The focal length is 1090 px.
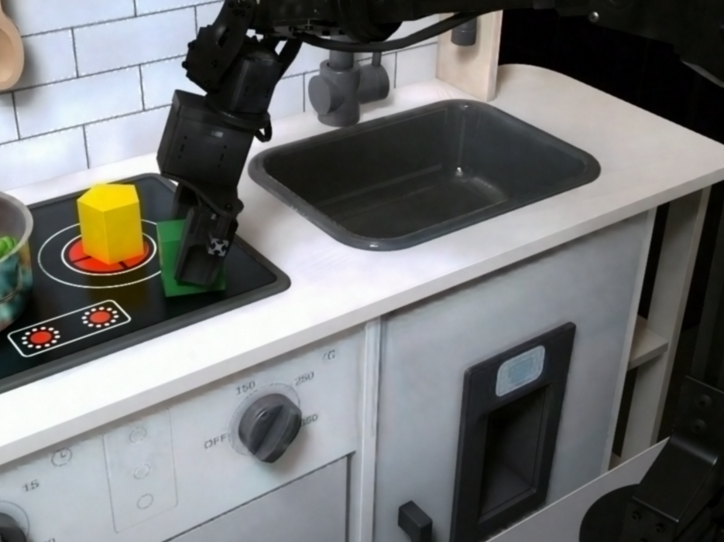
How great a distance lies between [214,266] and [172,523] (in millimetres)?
163

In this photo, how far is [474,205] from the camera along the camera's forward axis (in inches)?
36.01

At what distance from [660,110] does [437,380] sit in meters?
1.615

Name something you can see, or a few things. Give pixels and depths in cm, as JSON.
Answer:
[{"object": "yellow block", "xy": [121, 238], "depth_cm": 69.9}, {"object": "tap lever", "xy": [377, 64], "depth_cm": 91.1}, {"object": "oven knob", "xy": [271, 430], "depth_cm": 66.8}]

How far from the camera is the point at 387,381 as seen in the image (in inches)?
29.01

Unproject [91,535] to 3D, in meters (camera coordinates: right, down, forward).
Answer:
(-0.158, 0.155, 0.636)

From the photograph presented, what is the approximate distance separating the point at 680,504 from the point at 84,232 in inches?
16.14

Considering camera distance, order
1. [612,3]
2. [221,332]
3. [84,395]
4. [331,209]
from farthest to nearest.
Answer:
[331,209] > [221,332] > [84,395] > [612,3]

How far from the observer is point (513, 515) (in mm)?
906

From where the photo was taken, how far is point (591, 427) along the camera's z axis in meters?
0.932

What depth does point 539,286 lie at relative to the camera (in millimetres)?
795

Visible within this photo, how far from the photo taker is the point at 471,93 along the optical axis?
969 millimetres

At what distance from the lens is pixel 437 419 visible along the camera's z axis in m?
0.791

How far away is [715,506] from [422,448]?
30.3 centimetres

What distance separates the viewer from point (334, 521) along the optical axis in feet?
2.536

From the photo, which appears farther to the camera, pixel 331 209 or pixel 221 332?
pixel 331 209

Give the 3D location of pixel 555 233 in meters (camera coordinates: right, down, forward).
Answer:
(0.136, -0.026, 0.763)

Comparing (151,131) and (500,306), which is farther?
(151,131)
